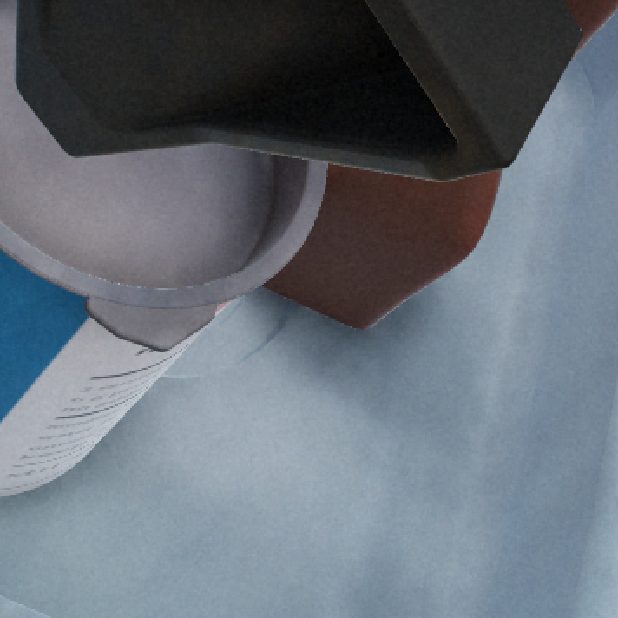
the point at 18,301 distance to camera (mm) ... 302
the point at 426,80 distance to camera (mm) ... 192
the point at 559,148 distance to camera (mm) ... 459
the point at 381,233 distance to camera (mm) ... 384
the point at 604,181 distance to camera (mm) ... 433
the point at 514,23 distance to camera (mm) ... 199
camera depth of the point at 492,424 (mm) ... 419
